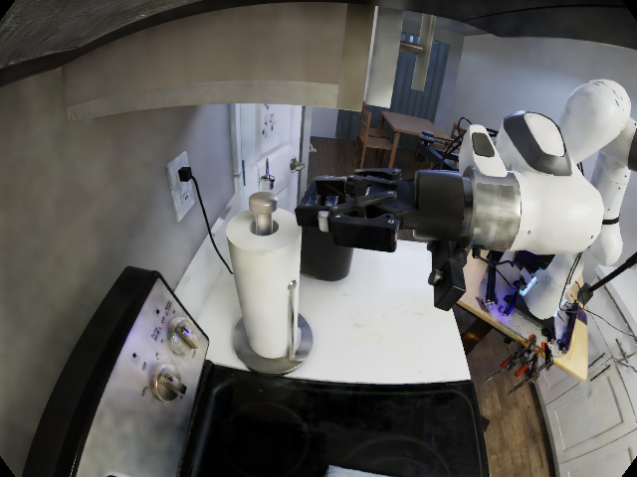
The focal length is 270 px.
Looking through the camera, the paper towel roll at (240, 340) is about 19.8 inches away.
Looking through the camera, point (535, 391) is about 44.8 inches away.
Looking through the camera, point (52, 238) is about 7.3 inches away.
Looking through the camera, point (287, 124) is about 40.4 inches away.
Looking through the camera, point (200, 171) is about 22.0 inches away.
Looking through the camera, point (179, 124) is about 16.9 inches away.
